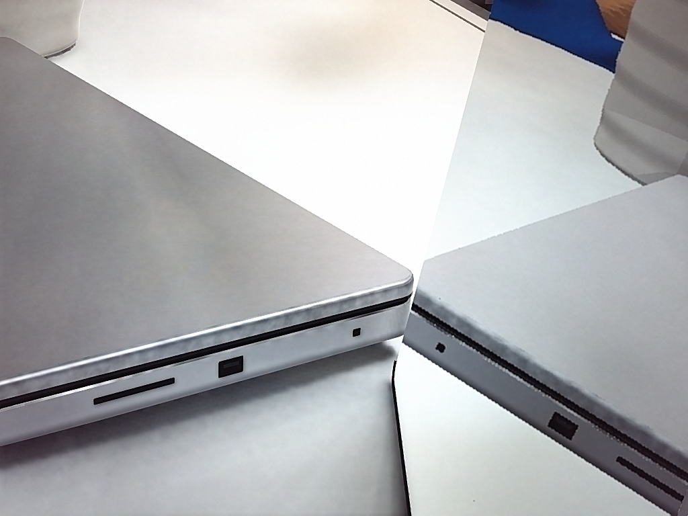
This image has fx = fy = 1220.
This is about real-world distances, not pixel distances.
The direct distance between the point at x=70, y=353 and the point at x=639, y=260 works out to 17.4 centimeters.
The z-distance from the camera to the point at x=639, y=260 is 16.8 centimeters.
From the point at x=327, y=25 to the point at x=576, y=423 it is 61.3 centimeters.
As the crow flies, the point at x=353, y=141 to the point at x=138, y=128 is 11.8 centimeters.
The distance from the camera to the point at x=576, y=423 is 18.1 centimeters.
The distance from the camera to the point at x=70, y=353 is 30.2 centimeters.
